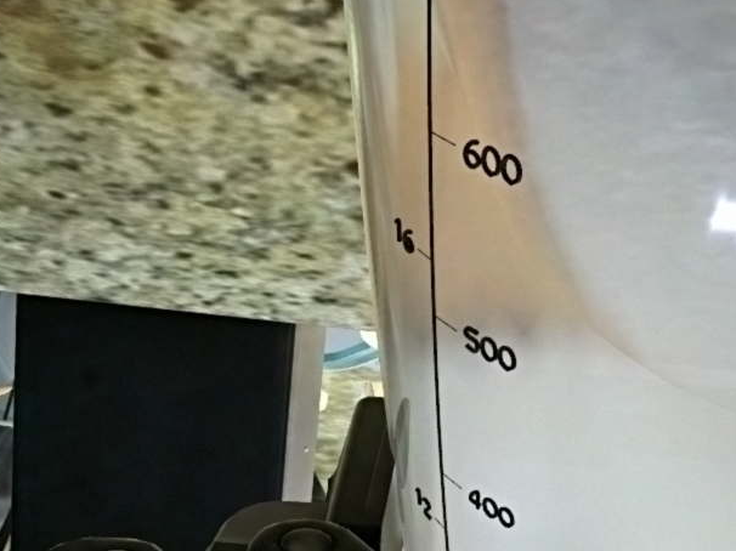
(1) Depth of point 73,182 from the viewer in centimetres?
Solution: Around 36 cm.
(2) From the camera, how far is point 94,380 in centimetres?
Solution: Around 52 cm.
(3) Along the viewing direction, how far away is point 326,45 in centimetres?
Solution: Around 26 cm.
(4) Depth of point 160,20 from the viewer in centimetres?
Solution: Around 26 cm.
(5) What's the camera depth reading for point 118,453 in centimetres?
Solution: Around 52 cm.
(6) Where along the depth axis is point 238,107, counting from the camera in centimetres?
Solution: Around 29 cm.
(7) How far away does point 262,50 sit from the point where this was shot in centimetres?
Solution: Around 27 cm.
